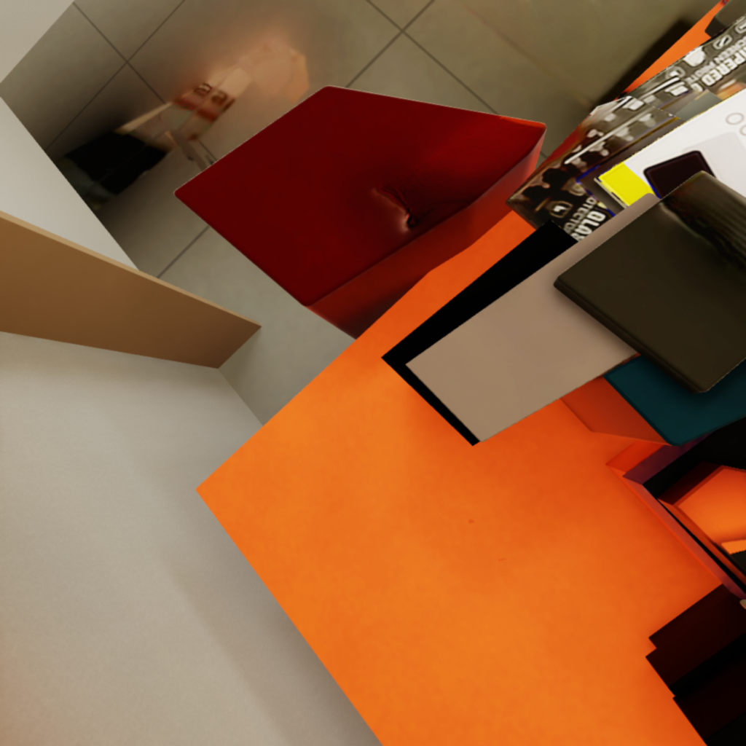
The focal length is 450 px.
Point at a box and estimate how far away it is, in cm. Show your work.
Position in the image: (511, 362)
Opposite edges: (529, 276), (599, 375)
Span in pixels = sqrt((599 - 529)^2 + (375 - 276)^2) = 121 px
Physical span: about 6.3 cm
Distance from the camera = focal length * physical span / span in pixels = 450 * 6.3 / 121 = 23.4 cm
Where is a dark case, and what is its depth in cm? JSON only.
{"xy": [693, 276], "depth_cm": 21.2}
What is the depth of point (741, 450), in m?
0.261
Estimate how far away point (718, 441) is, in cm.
26.4
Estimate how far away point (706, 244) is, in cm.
21.3
